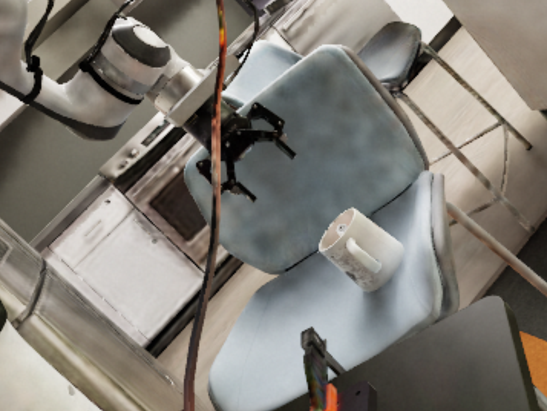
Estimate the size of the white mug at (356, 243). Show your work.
Actual size ~ 13.6 cm
Opposite edges: (332, 222), (392, 276)
Apparent size = sqrt((392 - 332)**2 + (276 - 222)**2) = 81 px
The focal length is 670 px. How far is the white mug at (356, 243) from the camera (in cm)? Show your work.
Distance = focal length * actual size / apparent size = 670 * 13.6 / 81 = 112.5 cm
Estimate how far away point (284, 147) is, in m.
1.032
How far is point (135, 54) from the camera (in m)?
0.921
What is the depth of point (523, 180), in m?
2.184
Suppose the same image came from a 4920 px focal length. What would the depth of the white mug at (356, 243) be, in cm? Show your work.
Distance = focal length * actual size / apparent size = 4920 * 13.6 / 81 = 826.1 cm
